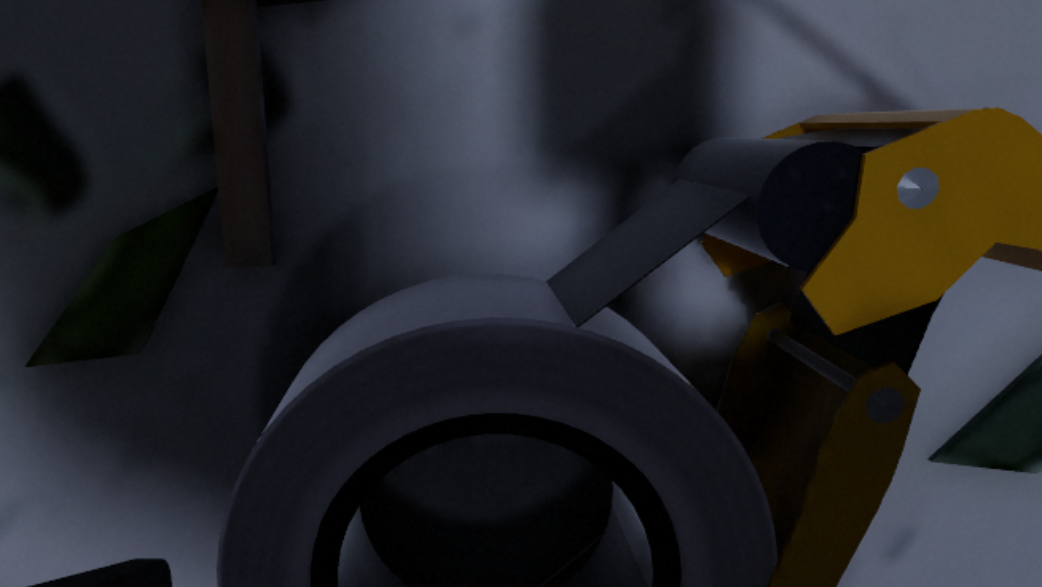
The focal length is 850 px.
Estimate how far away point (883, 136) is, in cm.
15.5
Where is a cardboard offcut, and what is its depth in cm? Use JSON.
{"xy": [255, 206], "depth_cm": 19.4}
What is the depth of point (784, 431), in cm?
19.8
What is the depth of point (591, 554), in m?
0.218
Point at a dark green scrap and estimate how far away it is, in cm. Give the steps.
Position in the image: (109, 311)
Opposite edges: (98, 260), (163, 306)
Span in the image = sqrt((163 - 98)^2 + (306 - 260)^2) = 80 px
Physical span ≈ 1.8 cm
Distance from the camera = focal length * physical span / span in the image = 850 * 1.8 / 80 = 19.1 cm
